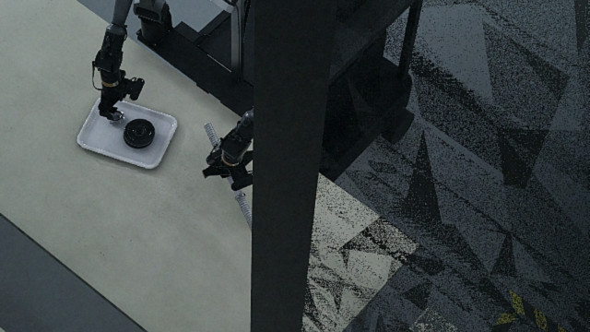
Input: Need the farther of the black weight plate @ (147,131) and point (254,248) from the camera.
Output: the black weight plate @ (147,131)
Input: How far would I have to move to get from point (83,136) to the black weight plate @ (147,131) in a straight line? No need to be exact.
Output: 0.2 m
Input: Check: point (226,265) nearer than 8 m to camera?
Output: yes
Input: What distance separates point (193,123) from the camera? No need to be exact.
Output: 3.7 m
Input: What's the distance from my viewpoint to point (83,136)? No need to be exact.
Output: 3.7 m
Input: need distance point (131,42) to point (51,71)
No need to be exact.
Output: 0.3 m
